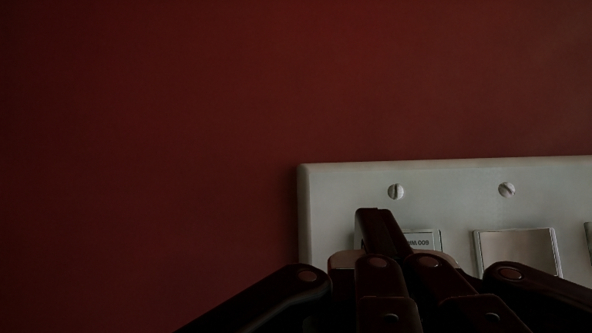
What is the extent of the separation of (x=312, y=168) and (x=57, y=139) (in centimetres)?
11.5

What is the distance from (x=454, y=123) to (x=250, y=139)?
9.1 centimetres

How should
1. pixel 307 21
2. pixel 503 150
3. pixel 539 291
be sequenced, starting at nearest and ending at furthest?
1. pixel 539 291
2. pixel 503 150
3. pixel 307 21

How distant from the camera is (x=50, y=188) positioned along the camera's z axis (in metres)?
0.214

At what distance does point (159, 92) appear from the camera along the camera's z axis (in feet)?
0.741

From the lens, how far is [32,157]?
8.59 inches

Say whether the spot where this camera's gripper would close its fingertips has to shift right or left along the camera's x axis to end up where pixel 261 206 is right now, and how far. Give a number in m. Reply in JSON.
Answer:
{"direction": "left", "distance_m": 0.040}

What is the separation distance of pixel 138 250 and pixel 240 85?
8.5cm

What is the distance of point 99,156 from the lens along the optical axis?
0.714ft

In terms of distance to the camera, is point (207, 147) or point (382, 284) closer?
point (382, 284)

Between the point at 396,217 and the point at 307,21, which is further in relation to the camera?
the point at 307,21

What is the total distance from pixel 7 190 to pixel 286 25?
0.145 metres

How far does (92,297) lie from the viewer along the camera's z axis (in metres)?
0.201

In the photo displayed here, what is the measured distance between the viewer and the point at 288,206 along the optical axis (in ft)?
0.687

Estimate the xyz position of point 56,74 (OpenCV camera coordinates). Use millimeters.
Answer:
(-111, -43, 230)

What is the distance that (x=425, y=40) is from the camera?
231 mm

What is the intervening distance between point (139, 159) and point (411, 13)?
143 millimetres

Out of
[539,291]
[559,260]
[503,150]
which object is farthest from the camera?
[503,150]

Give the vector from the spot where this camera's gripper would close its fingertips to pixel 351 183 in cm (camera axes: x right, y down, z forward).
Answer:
(-0.3, -1.7, 3.6)

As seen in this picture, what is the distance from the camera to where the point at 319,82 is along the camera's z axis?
0.226 metres

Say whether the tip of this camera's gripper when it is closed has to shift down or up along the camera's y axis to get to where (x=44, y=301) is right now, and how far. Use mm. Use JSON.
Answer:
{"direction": "down", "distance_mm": 31}

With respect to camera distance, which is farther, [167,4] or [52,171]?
[167,4]

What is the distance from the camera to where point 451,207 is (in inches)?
7.97

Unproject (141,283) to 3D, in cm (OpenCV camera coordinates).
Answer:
(-6.3, 4.8, 20.2)

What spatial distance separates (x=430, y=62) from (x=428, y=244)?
8.6cm

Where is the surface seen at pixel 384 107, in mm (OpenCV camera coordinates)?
(40, -26, 221)

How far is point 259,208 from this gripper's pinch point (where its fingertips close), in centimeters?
5.7
